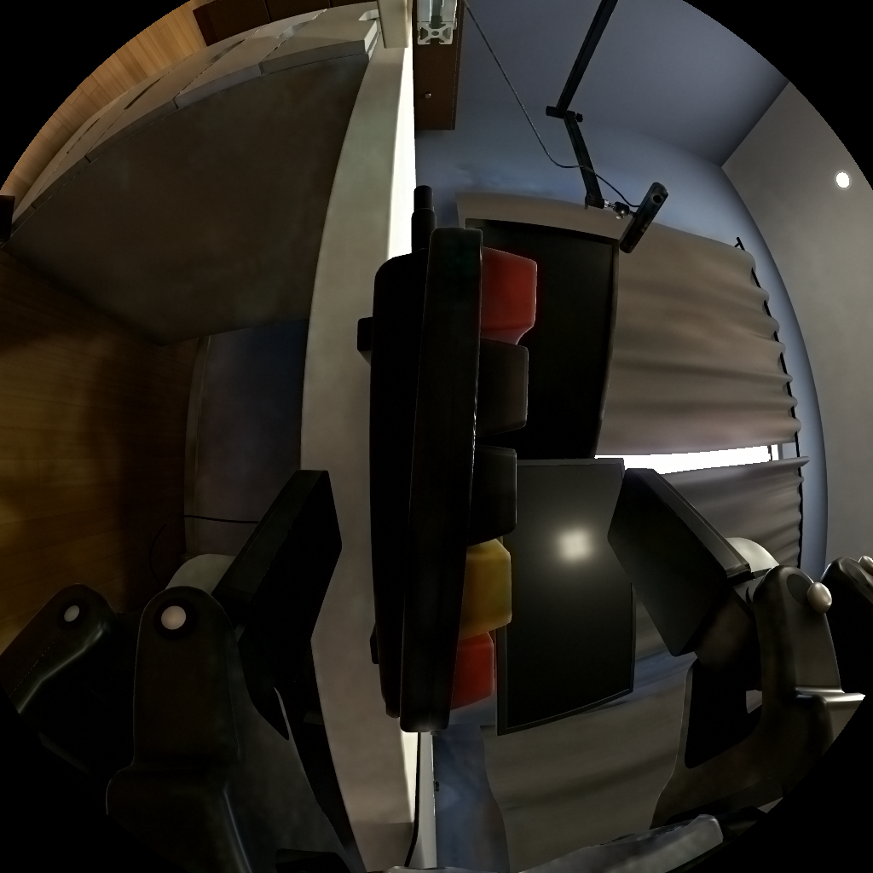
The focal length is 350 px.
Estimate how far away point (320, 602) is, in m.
0.060
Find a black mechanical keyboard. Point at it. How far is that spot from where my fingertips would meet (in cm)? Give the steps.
Where the fingertips would meet: pixel (478, 493), depth: about 8.0 cm
Black mechanical keyboard: pixel (443, 605), depth: about 5.4 cm
Ahead = object depth - fingertip depth = 5.4 - 8.0 = -2.6 cm
Right of the fingertips: about -0.9 cm
Down from the fingertips: about 1.5 cm
Straight-line distance = sqrt(ahead^2 + right^2 + down^2) = sqrt((-2.6)^2 + (-0.9)^2 + 1.5^2) = 3.1 cm
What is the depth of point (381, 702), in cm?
11.2
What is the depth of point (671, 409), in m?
0.888
